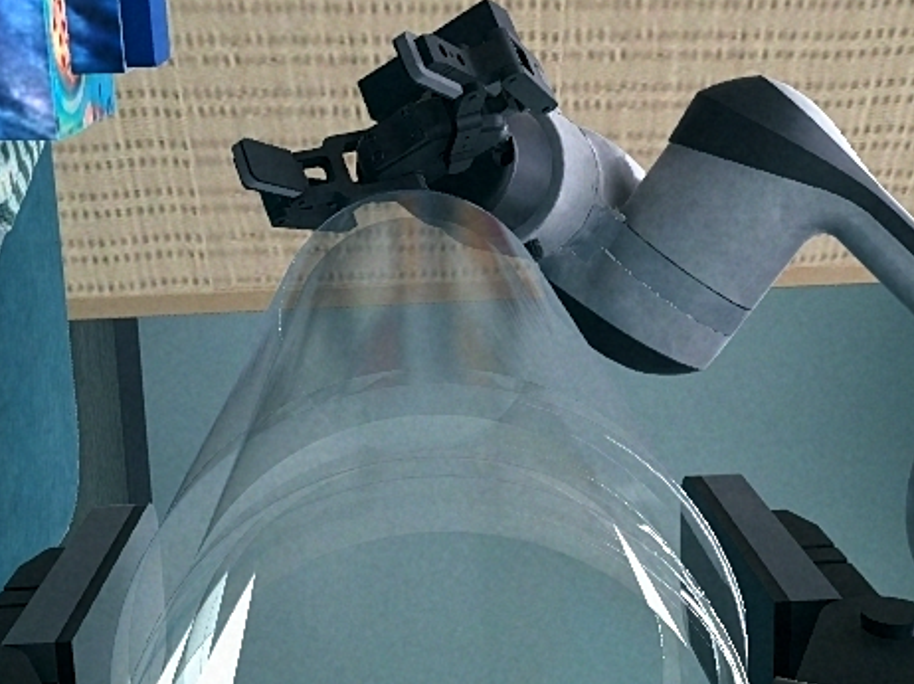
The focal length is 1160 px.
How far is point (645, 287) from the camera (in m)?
0.64
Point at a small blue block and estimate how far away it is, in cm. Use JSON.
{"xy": [129, 24], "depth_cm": 76.1}
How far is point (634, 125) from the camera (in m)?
1.21
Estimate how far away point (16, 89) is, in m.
0.72
